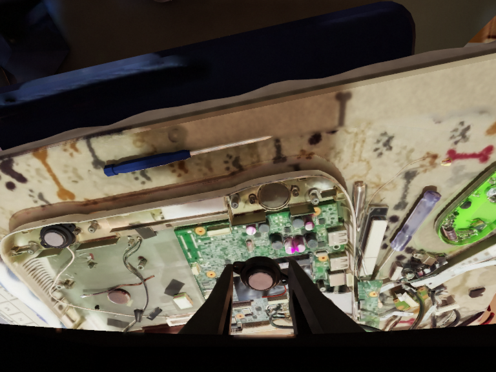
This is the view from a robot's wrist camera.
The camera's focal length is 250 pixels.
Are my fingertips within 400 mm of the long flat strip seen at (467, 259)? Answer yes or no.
yes
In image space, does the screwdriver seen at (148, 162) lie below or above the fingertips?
above
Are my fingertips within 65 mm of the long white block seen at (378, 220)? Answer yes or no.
no
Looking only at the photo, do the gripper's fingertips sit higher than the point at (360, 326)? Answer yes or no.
yes
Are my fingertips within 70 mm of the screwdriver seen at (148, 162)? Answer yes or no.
no
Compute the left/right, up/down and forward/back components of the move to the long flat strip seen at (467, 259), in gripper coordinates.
right by 173 mm, down by 44 mm and forward by 51 mm
